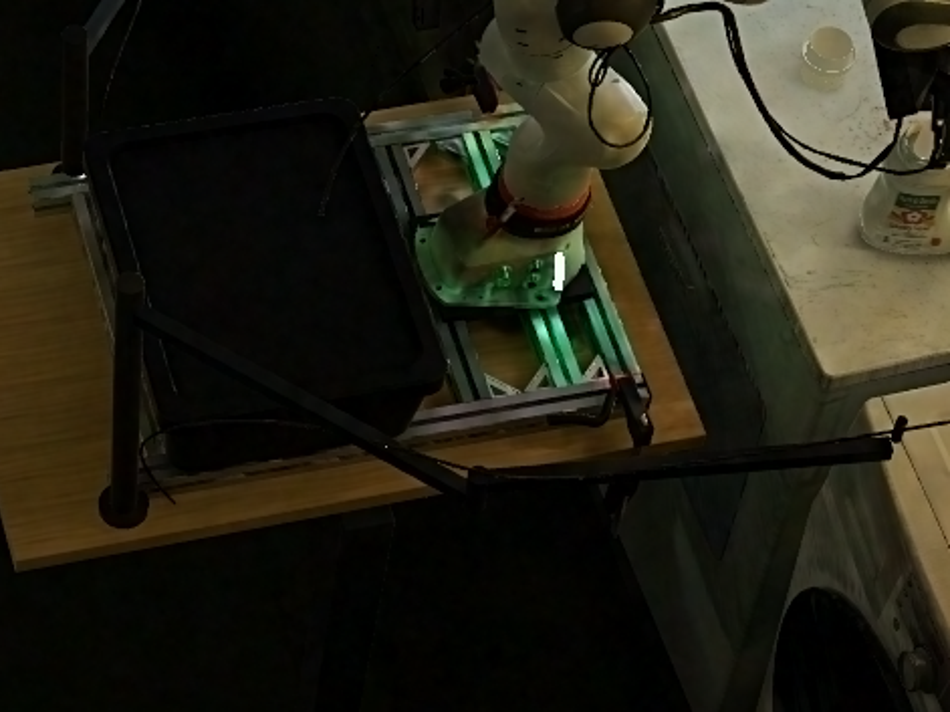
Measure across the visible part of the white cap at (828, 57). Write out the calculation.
Actual size: about 8.5 cm
Edges: (828, 26), (828, 90)
Size in pixels = 90 - 26 = 64 px
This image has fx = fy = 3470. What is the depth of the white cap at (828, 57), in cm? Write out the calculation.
Depth = focal length * actual size / size in pixels = 3470 * 8.5 / 64 = 460.9 cm
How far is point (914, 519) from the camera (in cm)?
415.2
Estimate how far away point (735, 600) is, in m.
4.865
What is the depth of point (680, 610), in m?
5.106
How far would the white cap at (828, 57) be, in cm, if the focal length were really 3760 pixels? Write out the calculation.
Depth = focal length * actual size / size in pixels = 3760 * 8.5 / 64 = 499.4 cm
